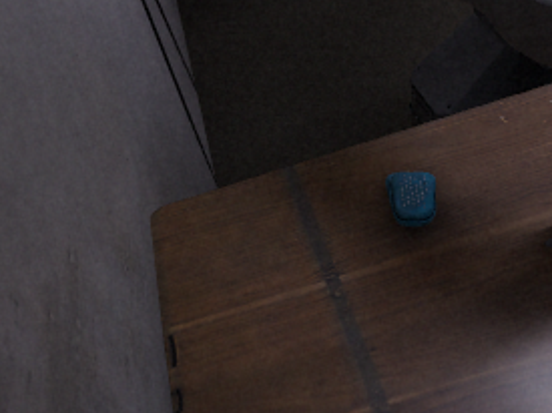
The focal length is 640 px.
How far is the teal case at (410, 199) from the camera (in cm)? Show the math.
Real size ~ 5.9 cm
Opposite edges: (389, 199), (435, 199)
Size in pixels = 435 - 389 = 46 px
Depth = focal length * real size / size in pixels = 640 * 5.9 / 46 = 82.1 cm
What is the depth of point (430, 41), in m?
2.429
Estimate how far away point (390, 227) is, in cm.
85.4
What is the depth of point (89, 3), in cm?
101.6
